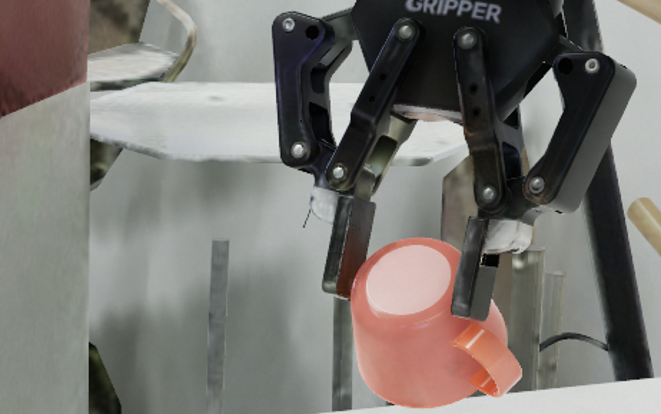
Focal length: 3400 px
**How far from the camera would you say the spot at pixel (49,327) is?
(A) 3.3 ft
(B) 1.5 ft
(C) 7.0 ft
(D) 14.8 ft**
C

**How far does the orange-red cup located at (419,333) lie from the point of view of this shot?
(A) 8.3 ft
(B) 4.1 ft**
B

**Please tell me the depth of the spot at pixel (65,68) as seen from the camera.
(A) 12.0 ft
(B) 4.0 ft
(C) 6.9 ft**
C

**What's the range from the camera to the spot at pixel (37,30)?
(A) 6.8 ft
(B) 12.8 ft
(C) 3.6 ft
(D) 24.2 ft**
A

**closer one? the spot at pixel (57,45) / the spot at pixel (382,118)
(A) the spot at pixel (382,118)
(B) the spot at pixel (57,45)**
A

**depth from camera for the spot at pixel (374,367)
(A) 7.3 ft
(B) 4.2 ft**
B

**distance from camera to the spot at pixel (302,161)?
(A) 2.0 ft
(B) 0.5 ft
(C) 1.0 ft
(D) 4.2 ft**
D

